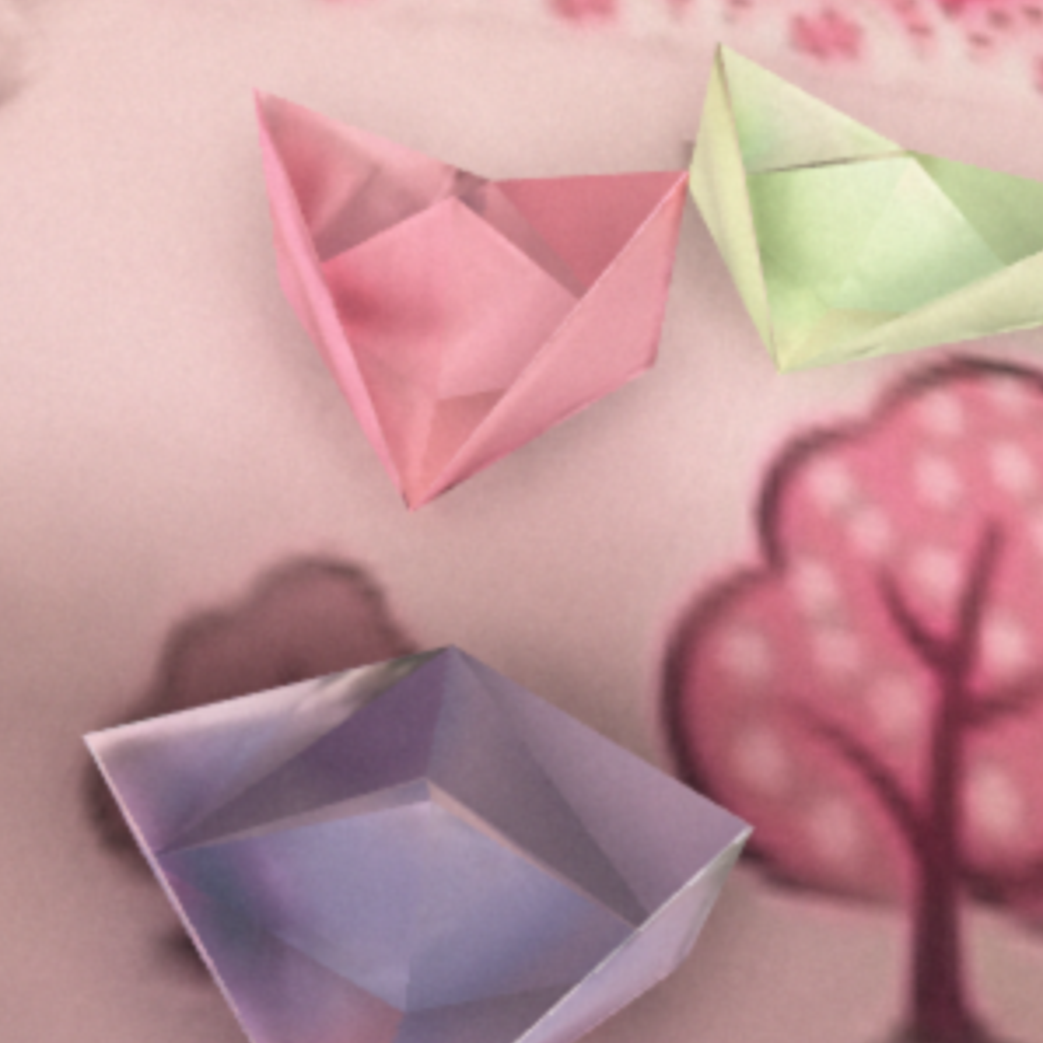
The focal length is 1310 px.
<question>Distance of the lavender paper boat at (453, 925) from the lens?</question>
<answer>About 0.115m</answer>
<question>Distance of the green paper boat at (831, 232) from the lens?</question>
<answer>About 0.171m</answer>
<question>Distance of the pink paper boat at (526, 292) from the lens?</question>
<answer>About 0.154m</answer>
